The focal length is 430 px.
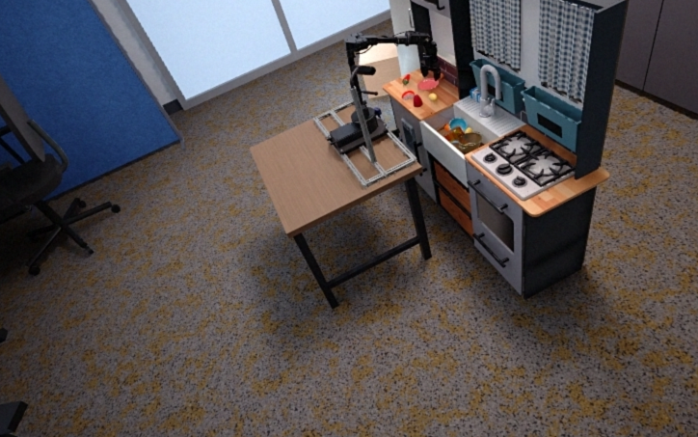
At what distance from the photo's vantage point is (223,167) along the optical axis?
2.986 m

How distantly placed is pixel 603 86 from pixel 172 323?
2018 millimetres

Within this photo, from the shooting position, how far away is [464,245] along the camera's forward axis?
1966 millimetres

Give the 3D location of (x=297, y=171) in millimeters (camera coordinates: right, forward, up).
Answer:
(-214, 1789, 195)

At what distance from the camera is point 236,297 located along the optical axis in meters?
2.121

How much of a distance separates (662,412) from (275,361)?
136.9 centimetres

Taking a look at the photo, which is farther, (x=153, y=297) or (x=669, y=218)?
(x=153, y=297)

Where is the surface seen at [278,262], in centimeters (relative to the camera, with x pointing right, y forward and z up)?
(-36.2, 220.9, -22.6)

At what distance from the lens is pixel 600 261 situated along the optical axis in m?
1.726

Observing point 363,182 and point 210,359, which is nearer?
point 363,182

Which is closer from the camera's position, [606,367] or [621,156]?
[606,367]

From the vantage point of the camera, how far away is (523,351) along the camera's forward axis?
1.562 meters

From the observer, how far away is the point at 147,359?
2.007m

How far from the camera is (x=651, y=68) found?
2.193 metres

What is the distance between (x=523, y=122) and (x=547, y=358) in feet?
2.826

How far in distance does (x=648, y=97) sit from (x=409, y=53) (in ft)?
4.388

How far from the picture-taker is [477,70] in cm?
166.1
